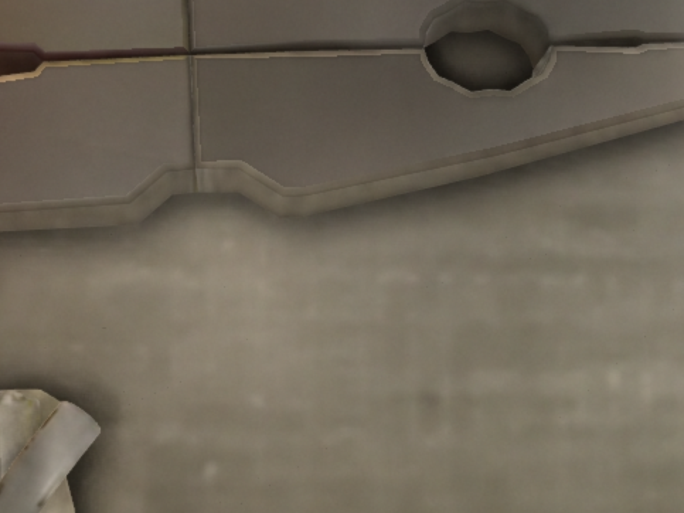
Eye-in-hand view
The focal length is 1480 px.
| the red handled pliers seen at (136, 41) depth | 15.7 centimeters |
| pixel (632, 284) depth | 16.9 centimeters |
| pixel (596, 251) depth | 17.0 centimeters |
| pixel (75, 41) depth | 15.7 centimeters |
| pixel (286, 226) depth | 16.9 centimeters |
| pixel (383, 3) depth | 16.0 centimeters |
